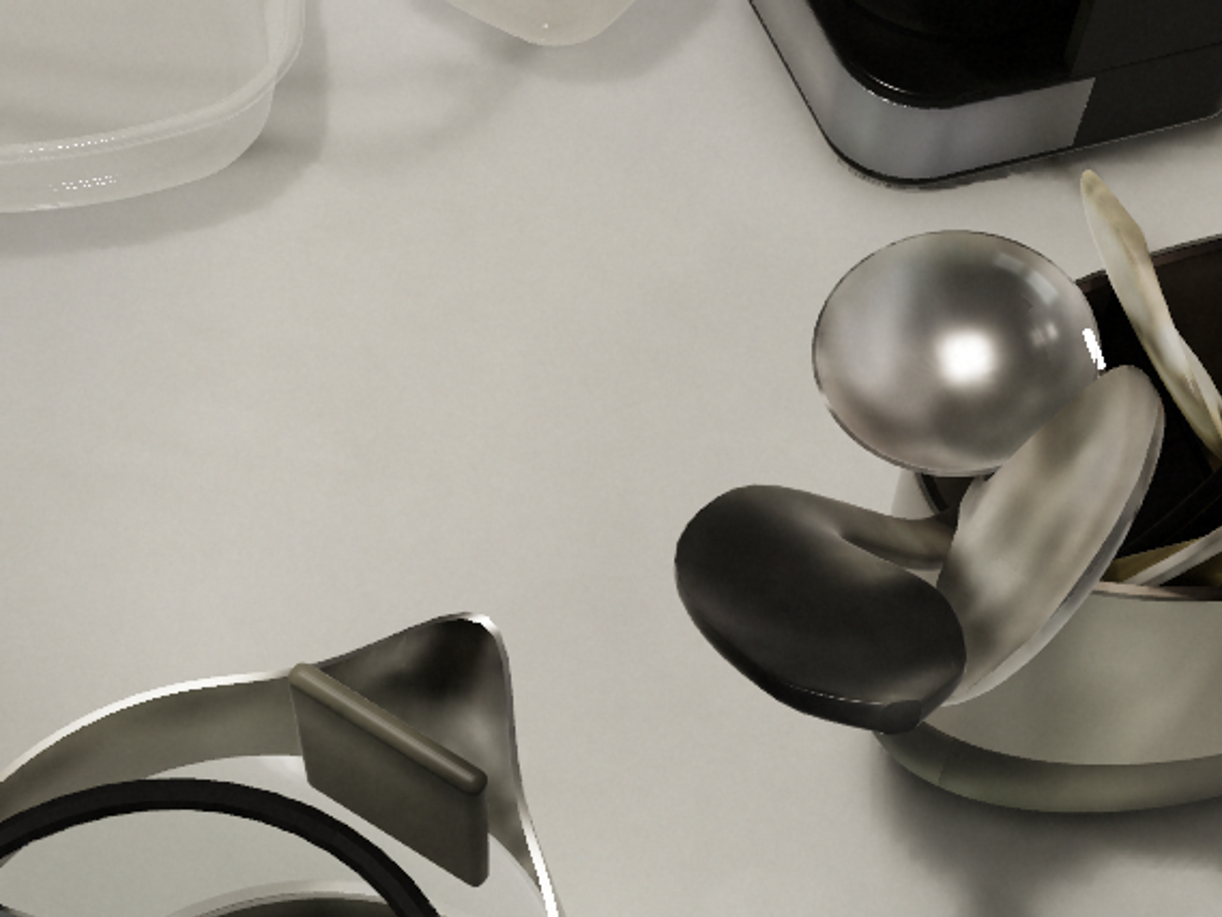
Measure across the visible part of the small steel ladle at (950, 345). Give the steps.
True size ≈ 6.2 cm
Opposite edges: (850, 435), (1047, 258)
Apparent size = sqrt((1047 - 850)^2 + (435 - 258)^2) = 265 px
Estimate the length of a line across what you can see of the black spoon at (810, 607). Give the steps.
True size ≈ 4.5 cm
Opposite edges: (678, 594), (959, 622)
Apparent size = sqrt((959 - 678)^2 + (622 - 594)^2) = 282 px
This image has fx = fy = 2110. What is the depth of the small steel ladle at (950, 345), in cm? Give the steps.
Depth = focal length * true size / apparent size = 2110 * 6.2 / 265 = 49.4 cm
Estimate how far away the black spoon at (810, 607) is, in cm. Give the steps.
Depth = focal length * true size / apparent size = 2110 * 4.5 / 282 = 33.7 cm
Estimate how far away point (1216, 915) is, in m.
0.616
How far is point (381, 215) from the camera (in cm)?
70.8
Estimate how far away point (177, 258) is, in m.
0.689
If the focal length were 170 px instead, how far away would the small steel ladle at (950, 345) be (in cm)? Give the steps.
Depth = focal length * true size / apparent size = 170 * 6.2 / 265 = 4.0 cm
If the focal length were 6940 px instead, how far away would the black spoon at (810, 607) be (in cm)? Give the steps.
Depth = focal length * true size / apparent size = 6940 * 4.5 / 282 = 110.7 cm
